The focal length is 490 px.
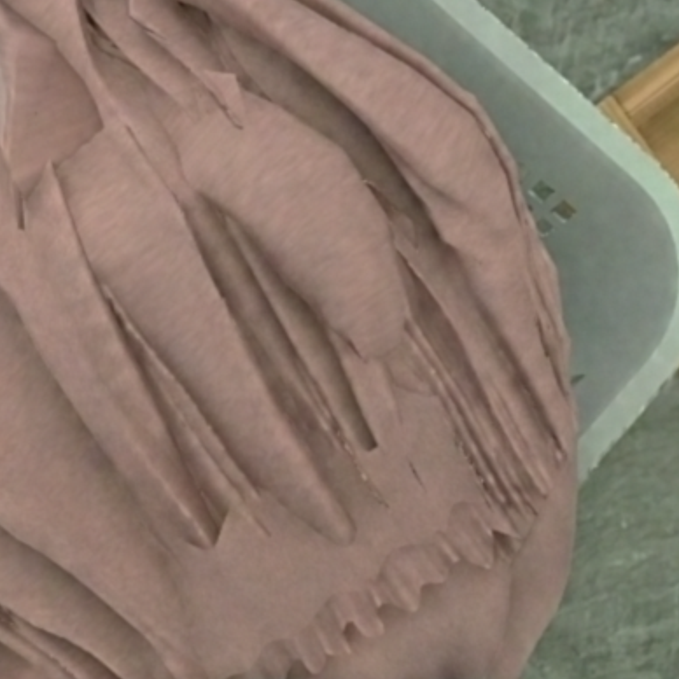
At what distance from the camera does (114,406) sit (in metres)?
0.132

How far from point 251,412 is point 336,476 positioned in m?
0.031

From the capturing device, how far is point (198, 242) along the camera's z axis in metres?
0.147

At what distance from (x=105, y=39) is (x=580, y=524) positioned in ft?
0.936

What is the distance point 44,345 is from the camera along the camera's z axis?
0.456ft

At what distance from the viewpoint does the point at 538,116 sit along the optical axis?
17.9 cm

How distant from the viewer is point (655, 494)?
0.819 feet

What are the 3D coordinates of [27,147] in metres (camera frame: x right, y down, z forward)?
(-0.081, -0.046, 0.143)

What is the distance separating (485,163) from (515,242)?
0.023 metres

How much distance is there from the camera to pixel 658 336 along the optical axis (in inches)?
6.41

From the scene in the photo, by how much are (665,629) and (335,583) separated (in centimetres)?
23.0

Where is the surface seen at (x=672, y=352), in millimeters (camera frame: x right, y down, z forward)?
(111, 7, 161)

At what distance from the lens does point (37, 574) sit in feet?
0.431

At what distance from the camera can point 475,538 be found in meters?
0.127

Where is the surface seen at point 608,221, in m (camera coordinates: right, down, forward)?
(0.097, -0.038, 0.184)

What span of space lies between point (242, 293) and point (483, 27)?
11.9 cm

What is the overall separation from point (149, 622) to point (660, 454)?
0.262m

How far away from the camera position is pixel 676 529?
0.808 feet
